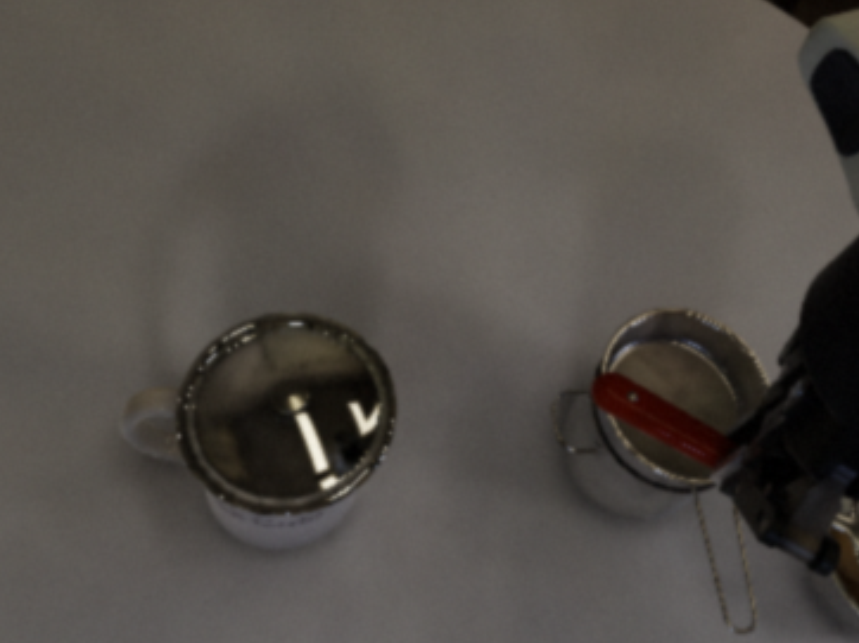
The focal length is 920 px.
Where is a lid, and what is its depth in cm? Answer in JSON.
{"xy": [245, 414], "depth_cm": 41.4}
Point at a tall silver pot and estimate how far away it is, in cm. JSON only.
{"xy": [611, 494], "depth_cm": 51.9}
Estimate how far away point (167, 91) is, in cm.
61.5
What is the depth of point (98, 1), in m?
0.640
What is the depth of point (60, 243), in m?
0.542
